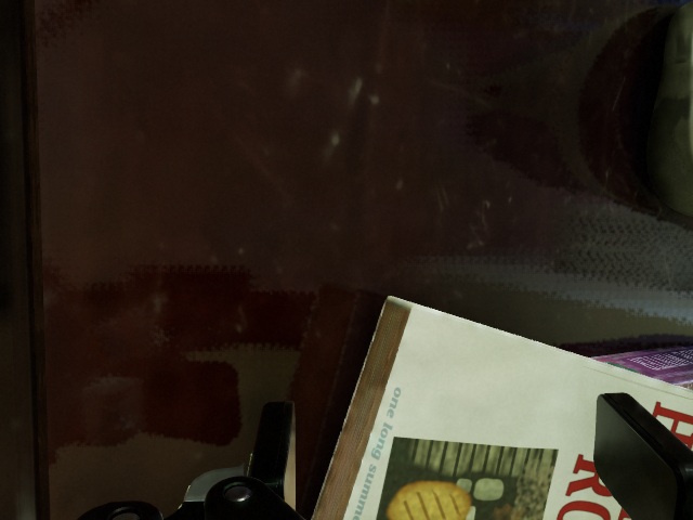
Prompt: left/right distance from the fingertips to the spot at pixel (x=292, y=27)
Answer in m. Reply in plain English.
Response: The lateral move that lines the hand up with the spot at pixel (x=292, y=27) is 0.037 meters to the left.

Prompt: The spot at pixel (x=629, y=295) — left of the gripper or not? (Y/N)
Response: N.

Prompt: How far is the spot at pixel (x=292, y=252) from my fingertips? Answer in m. Reply in plain English.
Response: The gap from the gripper tips to the spot at pixel (x=292, y=252) is around 0.060 meters.

